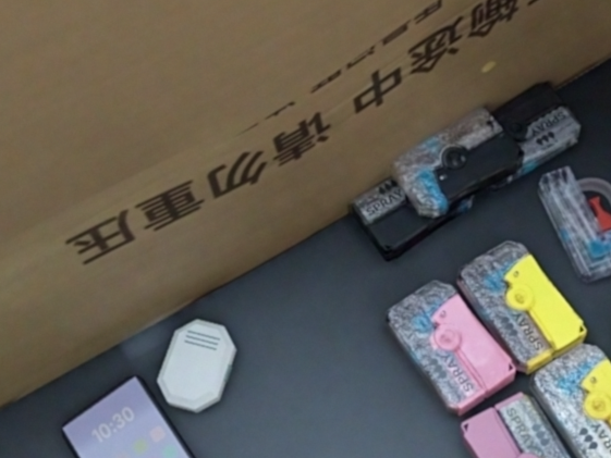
- the pink grey block seen at column 428, row 312 range from camera: 79.7 cm
- camera-to-yellow grey block seen at column 577, row 396 distance: 76.0 cm
- estimated 3D distance, the spot at pixel column 429, row 368 to the yellow grey block seen at column 577, row 396: 10.6 cm
